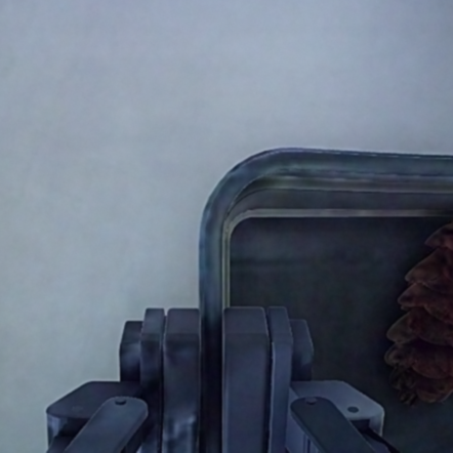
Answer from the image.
The pine cone: how far in front of the fingers, along the direction the hand points? Tell me briefly.
Answer:
22 millimetres or so.
Sideways and up-down adjustment to point the claw at the pine cone? Answer in a sentence.
Answer:
Go 72 millimetres right and 9 millimetres up.
